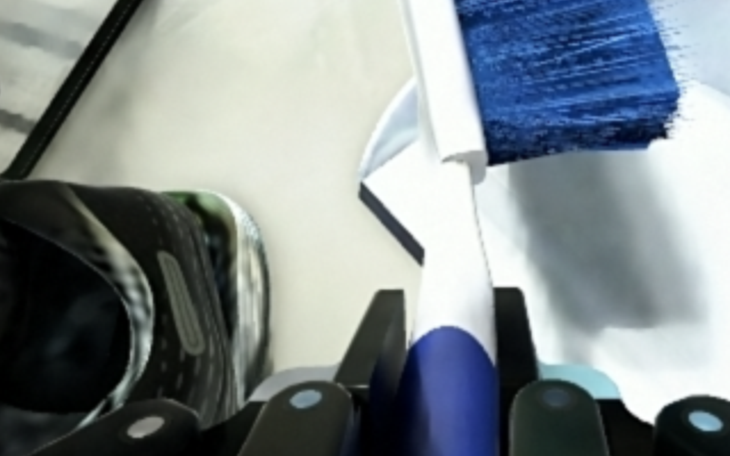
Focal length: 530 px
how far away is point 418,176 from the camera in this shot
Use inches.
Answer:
11.2
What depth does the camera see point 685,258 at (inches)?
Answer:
9.2
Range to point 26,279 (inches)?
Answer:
10.0
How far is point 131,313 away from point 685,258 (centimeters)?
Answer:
24.7
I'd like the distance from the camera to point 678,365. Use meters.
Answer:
0.223
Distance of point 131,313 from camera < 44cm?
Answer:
Yep.
